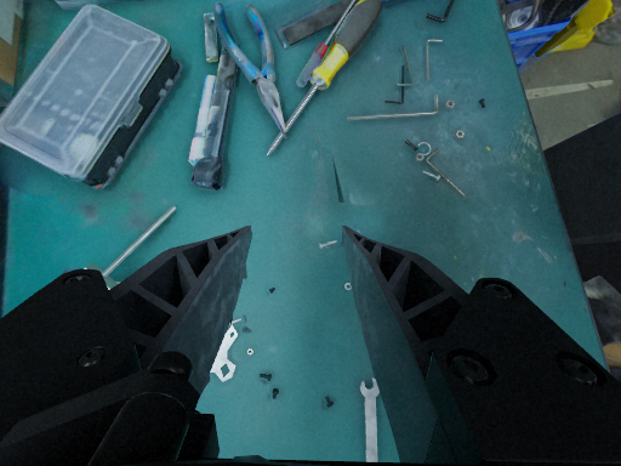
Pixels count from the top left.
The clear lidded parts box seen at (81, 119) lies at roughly 25 cm from the camera.
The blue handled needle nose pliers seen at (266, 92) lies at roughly 29 cm from the camera.
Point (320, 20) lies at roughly 32 cm from the camera.
